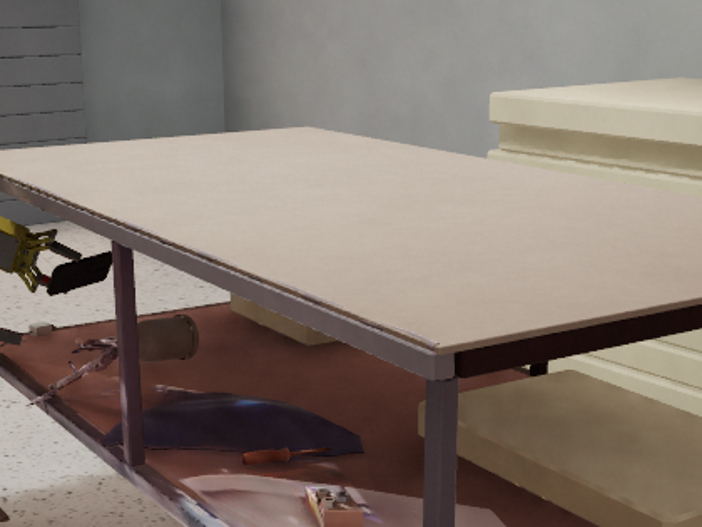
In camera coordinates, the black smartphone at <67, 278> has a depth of 2.45 m.
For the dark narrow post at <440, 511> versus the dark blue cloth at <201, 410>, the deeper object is the dark blue cloth.
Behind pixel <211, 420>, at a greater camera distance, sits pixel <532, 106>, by 1.81 m.
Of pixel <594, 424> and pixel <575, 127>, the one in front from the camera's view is pixel <594, 424>.
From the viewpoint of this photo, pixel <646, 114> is 3.68 m away.
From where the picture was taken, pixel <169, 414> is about 2.29 m away.
